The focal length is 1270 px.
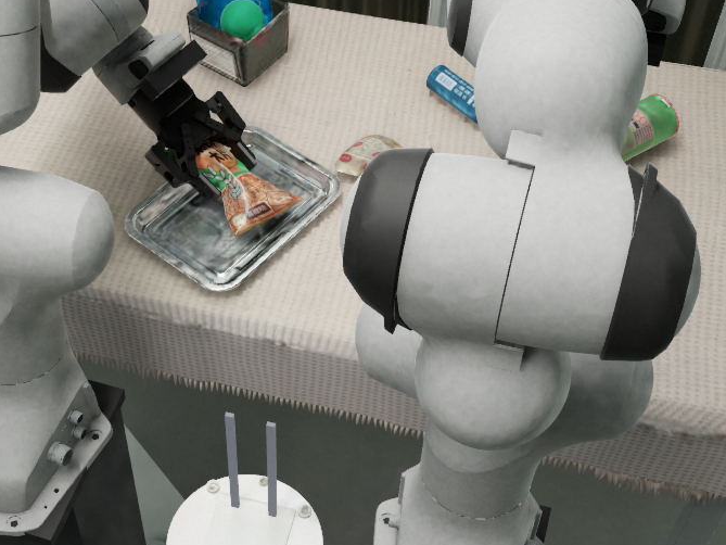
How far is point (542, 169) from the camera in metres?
0.76

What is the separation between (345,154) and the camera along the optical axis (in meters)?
1.69

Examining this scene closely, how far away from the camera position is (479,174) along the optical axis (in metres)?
0.76

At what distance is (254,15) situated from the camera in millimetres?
1742

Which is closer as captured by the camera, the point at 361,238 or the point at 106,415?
the point at 361,238

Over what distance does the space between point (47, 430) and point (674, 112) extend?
3.061ft

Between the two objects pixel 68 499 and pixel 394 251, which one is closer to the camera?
pixel 394 251

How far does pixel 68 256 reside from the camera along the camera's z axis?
1.12 meters

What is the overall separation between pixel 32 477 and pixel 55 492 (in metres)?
0.05

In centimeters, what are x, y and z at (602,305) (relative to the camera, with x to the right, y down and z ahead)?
(13.8, 1.9, 73.8)

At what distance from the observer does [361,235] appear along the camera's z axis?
2.490ft

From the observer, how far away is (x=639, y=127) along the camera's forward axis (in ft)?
5.58

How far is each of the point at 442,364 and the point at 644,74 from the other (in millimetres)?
226

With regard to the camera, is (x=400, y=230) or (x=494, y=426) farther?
(x=494, y=426)

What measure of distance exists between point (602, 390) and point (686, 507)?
30.45 inches

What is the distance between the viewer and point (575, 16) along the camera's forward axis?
2.575ft

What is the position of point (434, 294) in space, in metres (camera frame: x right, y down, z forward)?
(0.043, 0.013, 0.759)
